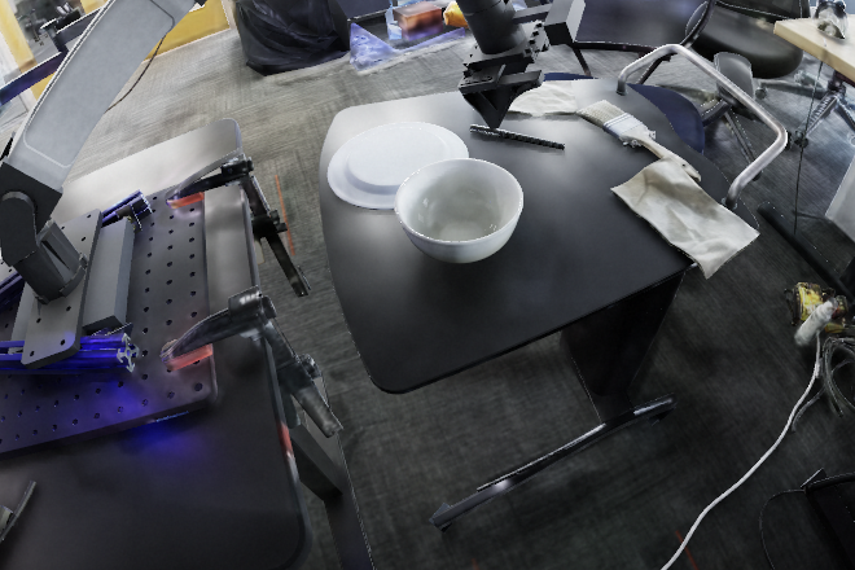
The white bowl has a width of 12.7 cm.
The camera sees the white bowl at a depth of 55.5 cm.
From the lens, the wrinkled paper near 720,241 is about 45.6 cm away.
